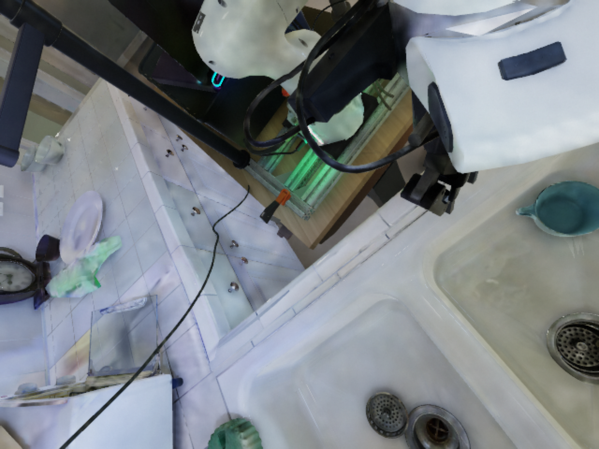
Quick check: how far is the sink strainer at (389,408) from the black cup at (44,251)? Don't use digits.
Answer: one thousand two hundred forty-seven millimetres
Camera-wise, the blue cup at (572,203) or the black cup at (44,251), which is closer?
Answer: the blue cup
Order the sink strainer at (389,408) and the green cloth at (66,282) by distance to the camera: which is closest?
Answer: the sink strainer
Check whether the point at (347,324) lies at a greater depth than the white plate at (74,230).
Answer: no
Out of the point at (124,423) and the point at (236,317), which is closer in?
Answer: the point at (124,423)
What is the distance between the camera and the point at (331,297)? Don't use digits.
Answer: five hundred six millimetres
